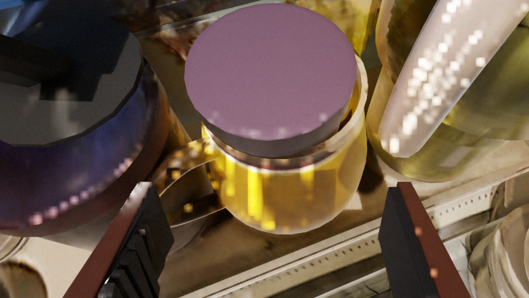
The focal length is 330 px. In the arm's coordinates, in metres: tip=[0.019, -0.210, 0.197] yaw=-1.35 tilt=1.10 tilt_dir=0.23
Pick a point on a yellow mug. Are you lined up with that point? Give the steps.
Yellow mug: at (277, 191)
Where the gripper would land if it went straight down: (284, 252)
Gap right in the picture: about -0.001 m
Gap up in the picture: about 0.016 m
Picture right, in the arm's axes = (cos(yaw), sin(yaw)) = (cos(-1.35), sin(-1.35)) = (0.219, -0.976)
Picture up, in the arm's axes = (-sin(yaw), cos(yaw)) = (0.976, 0.219)
Move = gap right * picture right + gap up * picture up = -0.001 * (0.219, -0.976) + 0.016 * (0.976, 0.219) = (0.015, 0.004) m
Target = tip + move = (0.019, -0.210) + (0.015, 0.004) = (0.034, -0.206) m
Distance to move = sqrt(0.015^2 + 0.004^2) = 0.016 m
Lined up (within 0.02 m)? 0.016 < 0.02, so yes
